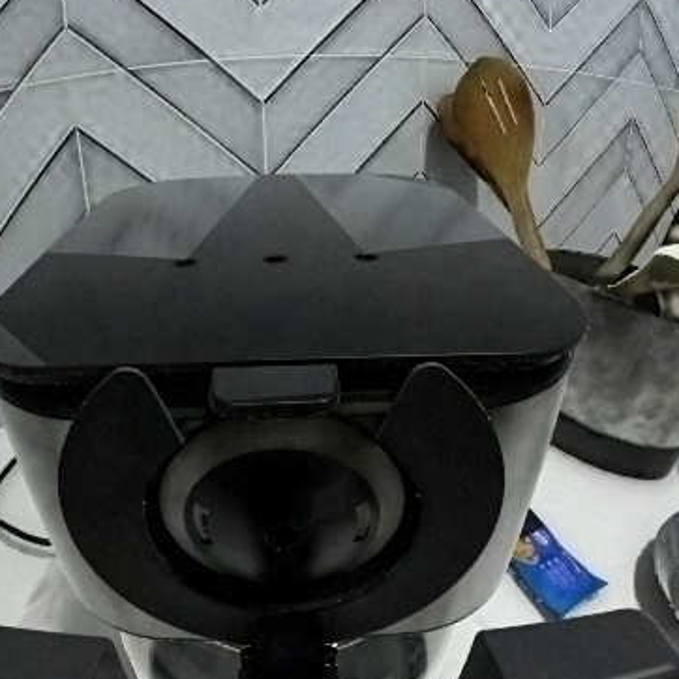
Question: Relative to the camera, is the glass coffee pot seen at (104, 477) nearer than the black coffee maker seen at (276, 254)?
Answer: Yes.

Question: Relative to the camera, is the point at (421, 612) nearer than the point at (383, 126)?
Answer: Yes.

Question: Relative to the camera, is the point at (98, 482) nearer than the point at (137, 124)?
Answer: Yes.

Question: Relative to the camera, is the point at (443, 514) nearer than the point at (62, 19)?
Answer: Yes.

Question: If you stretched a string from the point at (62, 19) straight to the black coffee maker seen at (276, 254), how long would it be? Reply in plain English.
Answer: They're about 0.350 m apart.

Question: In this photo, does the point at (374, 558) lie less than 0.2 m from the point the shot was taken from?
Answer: Yes.

